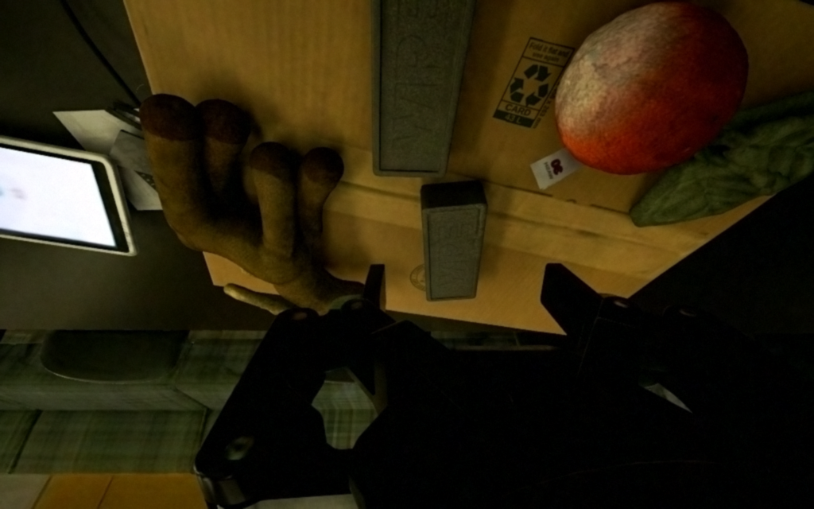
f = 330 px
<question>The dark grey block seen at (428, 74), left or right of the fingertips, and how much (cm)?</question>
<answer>left by 1.6 centimeters</answer>
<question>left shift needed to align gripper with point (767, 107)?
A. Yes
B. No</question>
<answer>B</answer>
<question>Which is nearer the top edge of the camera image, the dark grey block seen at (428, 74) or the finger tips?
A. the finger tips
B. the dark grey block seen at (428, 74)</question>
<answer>B</answer>
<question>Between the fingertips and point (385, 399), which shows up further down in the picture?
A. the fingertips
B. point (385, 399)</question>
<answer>B</answer>
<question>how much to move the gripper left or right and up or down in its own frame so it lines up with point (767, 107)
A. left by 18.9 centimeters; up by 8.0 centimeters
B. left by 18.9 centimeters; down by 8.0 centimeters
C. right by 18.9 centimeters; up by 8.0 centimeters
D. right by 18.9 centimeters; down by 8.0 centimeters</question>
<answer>C</answer>
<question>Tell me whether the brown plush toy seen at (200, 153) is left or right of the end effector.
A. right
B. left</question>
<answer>B</answer>
